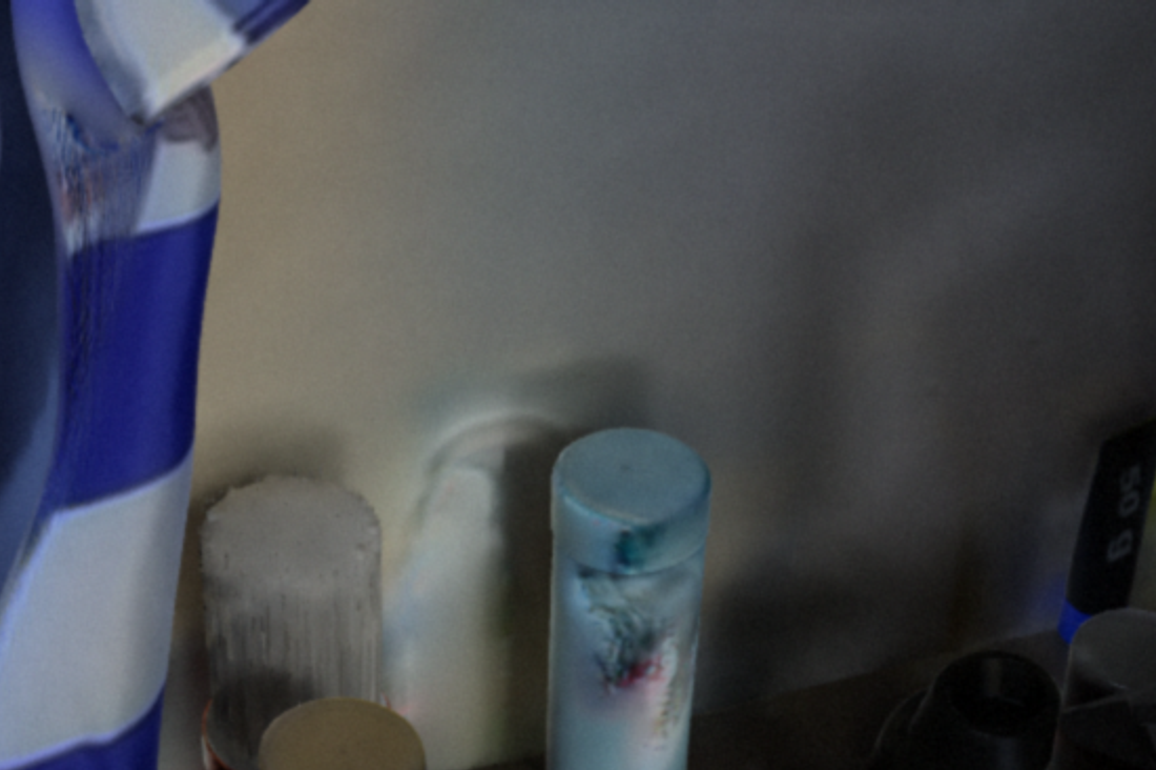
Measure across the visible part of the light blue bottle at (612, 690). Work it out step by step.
True size ≈ 4.1 cm
Edge pixels: (548, 688), (693, 693)
Size in the image = sqrt((693 - 548)^2 + (693 - 688)^2) = 145 px
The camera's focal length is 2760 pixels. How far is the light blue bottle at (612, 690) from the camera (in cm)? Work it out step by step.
Depth = focal length * true size / size in the image = 2760 * 4.1 / 145 = 78.0 cm
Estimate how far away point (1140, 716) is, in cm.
58.6
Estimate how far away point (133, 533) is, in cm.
46.0
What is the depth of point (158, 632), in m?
0.470
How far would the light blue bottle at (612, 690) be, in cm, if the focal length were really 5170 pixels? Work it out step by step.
Depth = focal length * true size / size in the image = 5170 * 4.1 / 145 = 146.2 cm
